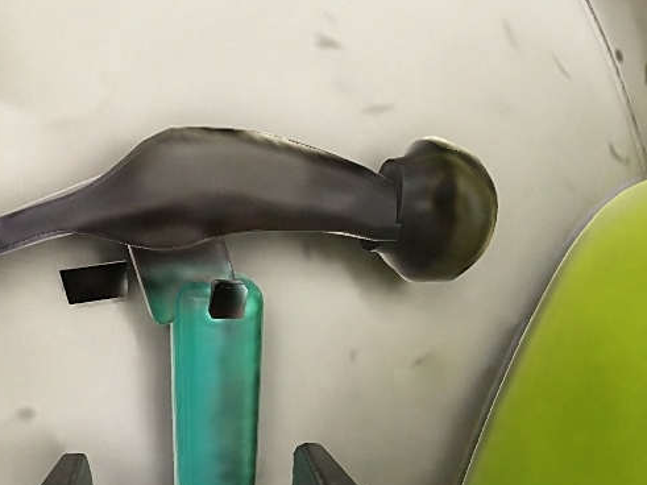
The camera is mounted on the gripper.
Please estimate how far the surface at column 509, row 399 lies from the hammer at column 298, row 185.
A. 5.8 centimetres
B. 10.0 centimetres
B
The hammer at column 298, row 185 is how far from the camera?
A. 9.4 centimetres
B. 4.5 centimetres
A
Tell me the distance from the camera to the surface at column 533, row 351.
A. 14.1 centimetres
B. 9.0 centimetres
A
Report the depth value at the surface at column 266, row 174.
A. 3.0 centimetres
B. 9.1 centimetres
C. 1.8 centimetres
D. 5.3 centimetres
B
which of the surface at column 484, row 158 and the surface at column 597, row 446 does the camera see from farther away
A. the surface at column 484, row 158
B. the surface at column 597, row 446
A
Tell me which of the surface at column 54, row 75 and the surface at column 509, row 399 is more distant from the lens.
A. the surface at column 509, row 399
B. the surface at column 54, row 75
A
Between the surface at column 490, row 274 and the surface at column 484, row 158, what's the distance?
A. 6.3 centimetres
B. 3.9 centimetres
C. 2.4 centimetres
D. 1.4 centimetres
B
Measure how far the surface at column 266, row 174 and the surface at column 533, row 351 are from each other.
A. 6.3 centimetres
B. 10.5 centimetres
B
